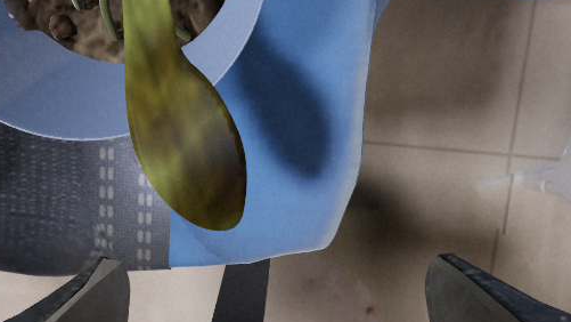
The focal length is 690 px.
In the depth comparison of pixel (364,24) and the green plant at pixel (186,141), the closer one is the green plant at pixel (186,141).
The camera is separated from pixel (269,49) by thirty-eight centimetres.
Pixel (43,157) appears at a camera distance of forty centimetres.
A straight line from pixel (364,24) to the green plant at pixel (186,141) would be fourteen centimetres long.
